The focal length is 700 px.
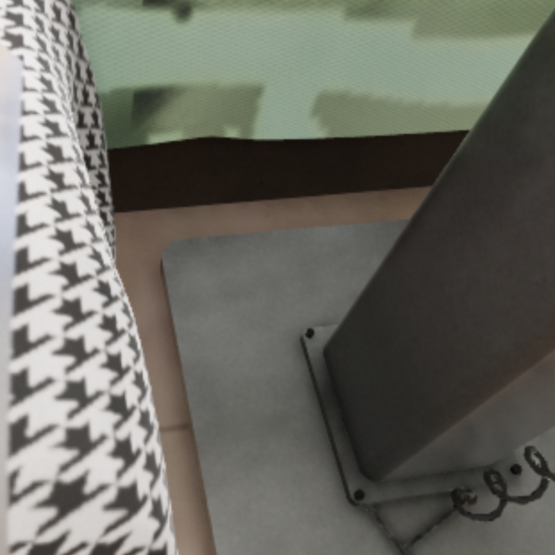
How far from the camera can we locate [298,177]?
940 mm

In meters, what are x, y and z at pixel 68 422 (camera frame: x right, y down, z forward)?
(-0.094, 0.065, 0.311)

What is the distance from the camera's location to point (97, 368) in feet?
1.115

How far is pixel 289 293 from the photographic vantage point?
0.870 metres

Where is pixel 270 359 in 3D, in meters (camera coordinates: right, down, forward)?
(-0.011, 0.092, 0.820)

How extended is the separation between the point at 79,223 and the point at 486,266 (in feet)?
0.951

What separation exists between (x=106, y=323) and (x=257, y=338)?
18.70 inches

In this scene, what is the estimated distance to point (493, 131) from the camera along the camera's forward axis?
48.9 centimetres

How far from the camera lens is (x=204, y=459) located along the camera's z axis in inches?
29.31

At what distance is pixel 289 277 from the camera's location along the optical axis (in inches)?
34.72

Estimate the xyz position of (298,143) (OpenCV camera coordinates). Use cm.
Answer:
(2.6, -16.8, 86.9)

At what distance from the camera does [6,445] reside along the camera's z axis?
29.5 centimetres

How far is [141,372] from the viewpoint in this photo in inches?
15.16

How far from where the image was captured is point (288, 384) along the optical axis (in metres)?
0.810
